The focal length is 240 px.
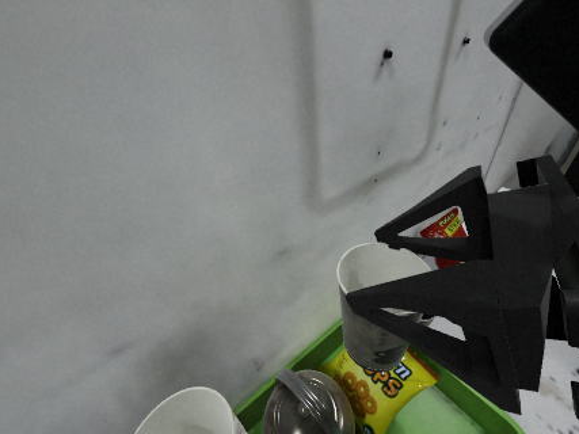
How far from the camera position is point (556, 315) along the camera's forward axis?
0.321 feet

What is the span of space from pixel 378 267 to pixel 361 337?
5.8cm

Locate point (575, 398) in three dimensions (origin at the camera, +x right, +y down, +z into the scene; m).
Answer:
(0.098, 0.062, 0.075)

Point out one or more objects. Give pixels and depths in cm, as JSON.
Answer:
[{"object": "metal kettle", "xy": [345, 410], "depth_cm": 29.5}]

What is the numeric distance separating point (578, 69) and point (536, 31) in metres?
0.014

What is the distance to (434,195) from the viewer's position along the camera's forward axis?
0.487 feet

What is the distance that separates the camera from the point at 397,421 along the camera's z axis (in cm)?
33.9

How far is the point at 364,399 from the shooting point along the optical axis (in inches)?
12.65

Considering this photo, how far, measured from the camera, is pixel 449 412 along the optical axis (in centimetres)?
33.5

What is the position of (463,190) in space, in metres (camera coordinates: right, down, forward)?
(0.104, -0.016, 0.134)

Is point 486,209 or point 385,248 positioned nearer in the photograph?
point 486,209

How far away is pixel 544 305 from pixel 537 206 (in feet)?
0.155

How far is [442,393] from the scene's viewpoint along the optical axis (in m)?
0.354

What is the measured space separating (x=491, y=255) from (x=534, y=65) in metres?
0.127

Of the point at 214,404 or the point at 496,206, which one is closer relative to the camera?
the point at 496,206

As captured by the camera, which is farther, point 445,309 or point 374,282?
point 374,282

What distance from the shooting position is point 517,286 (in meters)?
0.070

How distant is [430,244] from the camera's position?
0.538ft
